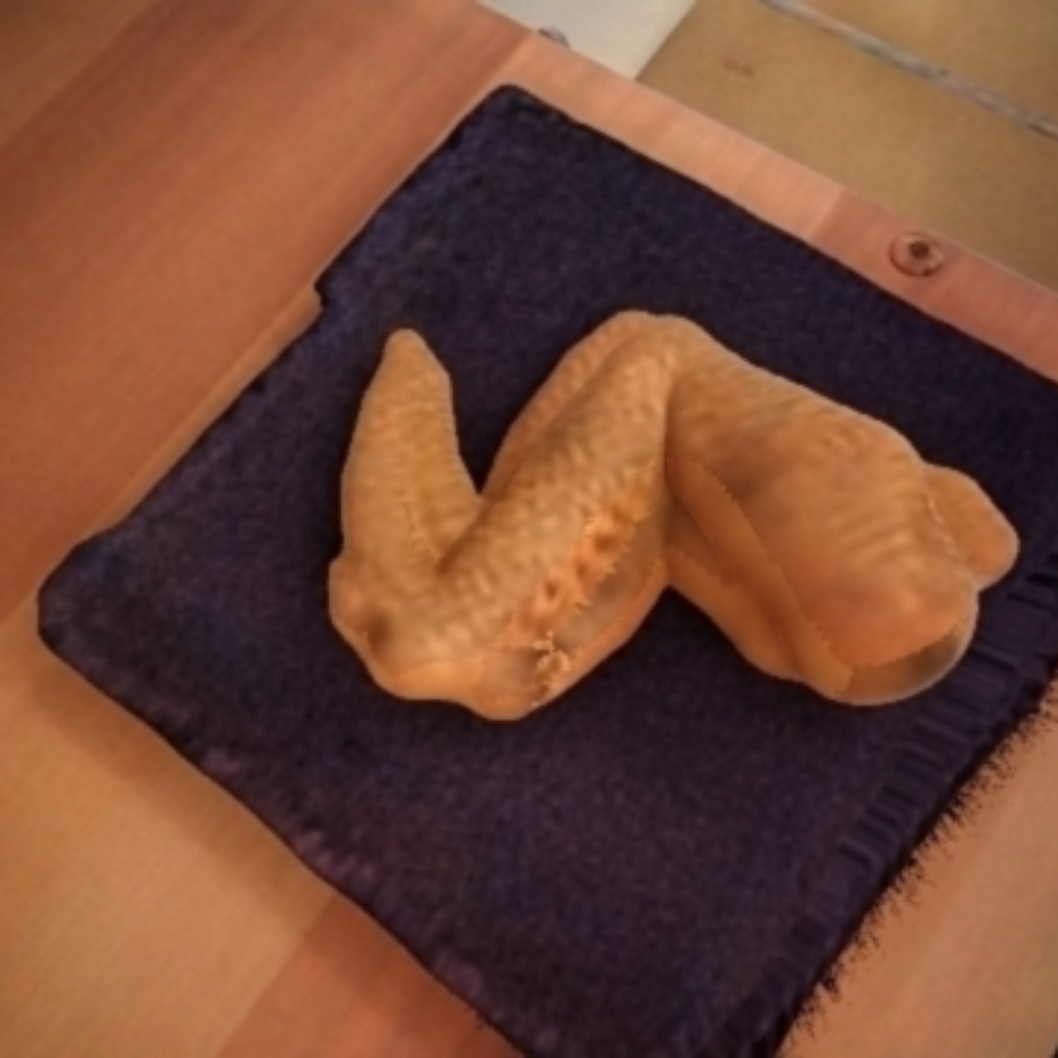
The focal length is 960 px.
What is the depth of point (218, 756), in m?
0.11
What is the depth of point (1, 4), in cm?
17.0
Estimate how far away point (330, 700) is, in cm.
11.2
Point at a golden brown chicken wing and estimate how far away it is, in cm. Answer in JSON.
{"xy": [836, 506], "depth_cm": 8.9}
